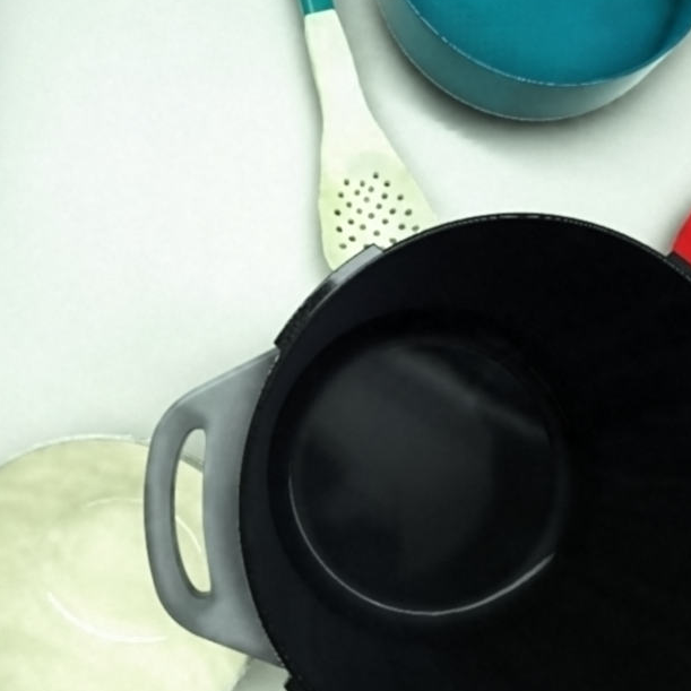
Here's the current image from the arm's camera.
(1) How far off is the skimmer located at (354, 147) from whoever took this picture? Use cm.
Solution: Roughly 21.2cm
(2) What distance separates the black pot located at (526, 499) from the camera? Use cm.
Solution: Roughly 19.5cm
(3) Give me the range from the camera to the surface at (161, 458). Use cm.
Solution: Roughly 11.2cm
(4) Estimate the camera's range to the surface at (598, 140). Use cm.
Solution: Roughly 22.3cm
(5) 7.6cm: is the surface at (654, 503) farther than that from the camera? Return a boolean.
Solution: True
(6) What is the distance between the camera and the surface at (428, 685)? Use cm.
Solution: Roughly 14.5cm
(7) Give the 3D distance separating the skimmer located at (354, 147) and the black pot located at (526, 499). Use cm.
Solution: Roughly 13.0cm
